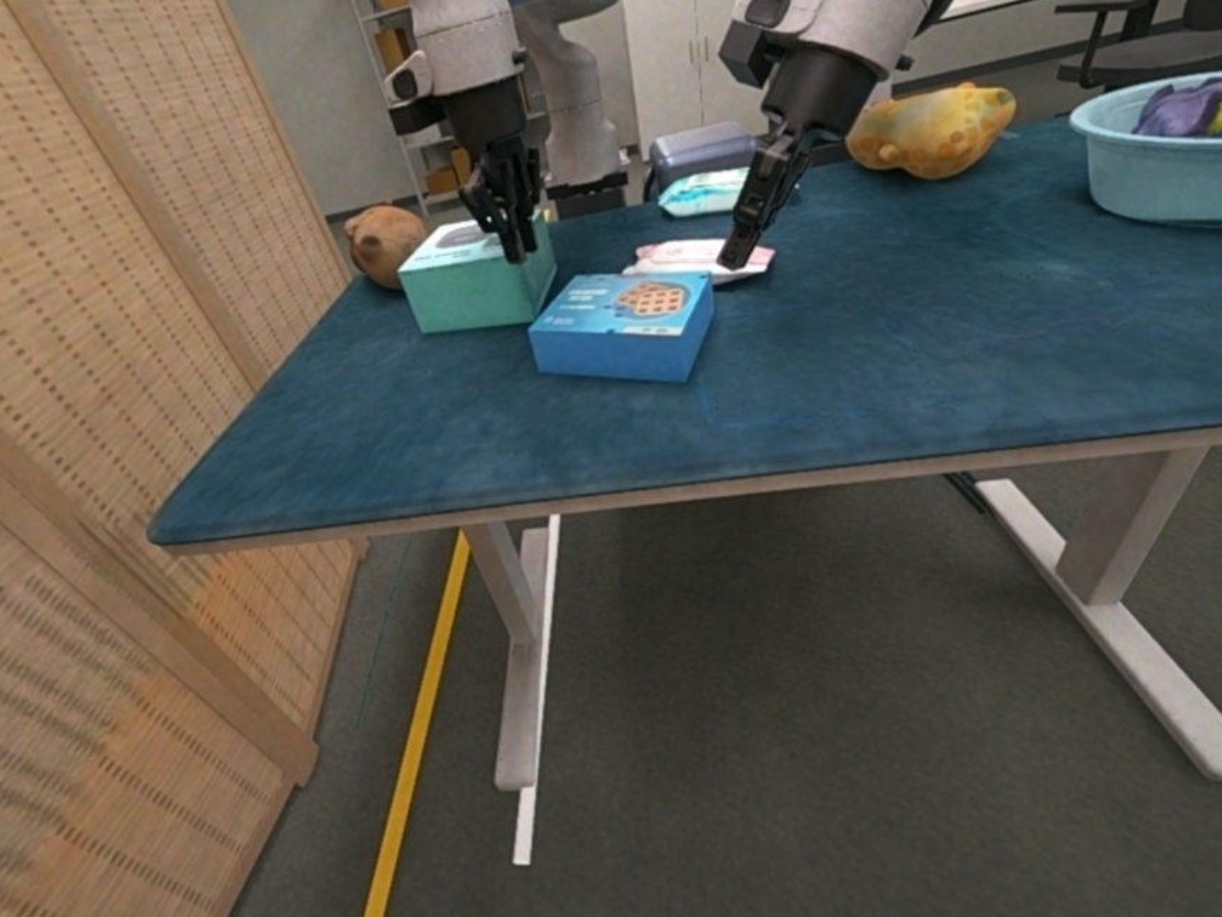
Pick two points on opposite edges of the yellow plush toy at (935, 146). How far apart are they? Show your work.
Actual size ~ 12.1 cm
Edge pixels: (924, 93), (942, 177)
Size in the image = sqrt((942 - 924)**2 + (177 - 93)**2) = 86 px
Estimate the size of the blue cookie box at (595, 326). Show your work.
Actual size ~ 18.6 cm
Edge pixels: (531, 326), (708, 326)
Size in the image = 708 - 531 = 177 px
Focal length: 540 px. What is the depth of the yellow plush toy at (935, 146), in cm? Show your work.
Depth = focal length * actual size / size in the image = 540 * 12.1 / 86 = 76.0 cm
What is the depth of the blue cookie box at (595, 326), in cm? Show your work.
Depth = focal length * actual size / size in the image = 540 * 18.6 / 177 = 56.7 cm
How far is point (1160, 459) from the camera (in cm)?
76.6
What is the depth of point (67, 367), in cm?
75.0
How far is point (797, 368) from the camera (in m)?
0.50
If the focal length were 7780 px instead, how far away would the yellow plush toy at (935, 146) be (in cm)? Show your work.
Depth = focal length * actual size / size in the image = 7780 * 12.1 / 86 = 1094.6 cm
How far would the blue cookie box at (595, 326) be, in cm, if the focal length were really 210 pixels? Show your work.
Depth = focal length * actual size / size in the image = 210 * 18.6 / 177 = 22.1 cm
